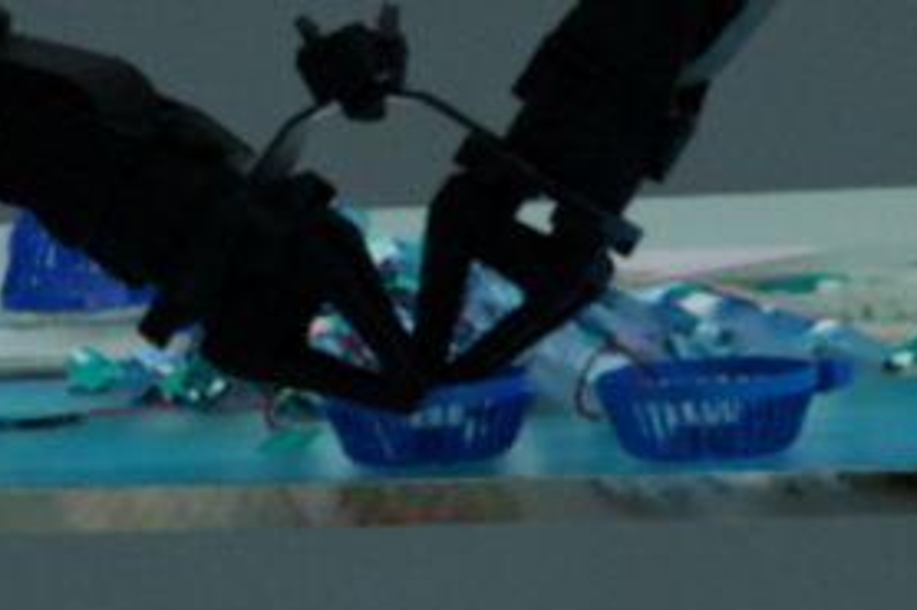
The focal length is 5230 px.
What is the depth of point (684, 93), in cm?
209.5
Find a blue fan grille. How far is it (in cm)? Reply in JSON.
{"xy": [410, 453], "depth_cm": 207.5}
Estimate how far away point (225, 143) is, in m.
2.080
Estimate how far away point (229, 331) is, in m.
2.067
